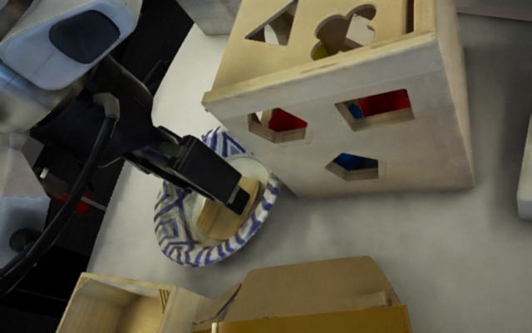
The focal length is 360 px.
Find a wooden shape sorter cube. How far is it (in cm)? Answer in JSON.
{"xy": [405, 162], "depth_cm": 24.1}
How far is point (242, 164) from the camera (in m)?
0.390
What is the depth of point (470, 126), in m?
0.278
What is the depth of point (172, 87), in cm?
57.2
